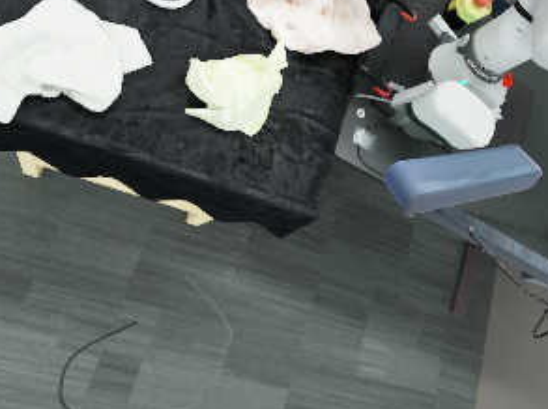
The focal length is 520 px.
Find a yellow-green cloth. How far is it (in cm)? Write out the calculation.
Position in the image: (242, 105)
Edge pixels: (187, 83), (278, 88)
Size in pixels = √((278 - 187)² + (88 - 83)²) = 91 px
Physical size ≈ 15.5 cm
Distance from the camera = focal length × physical size / size in pixels = 520 × 15.5 / 91 = 88.6 cm
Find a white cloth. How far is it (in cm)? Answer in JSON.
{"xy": [96, 55], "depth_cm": 82.0}
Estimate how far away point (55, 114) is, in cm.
79.5
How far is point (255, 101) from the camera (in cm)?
88.6
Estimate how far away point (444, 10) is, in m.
1.353
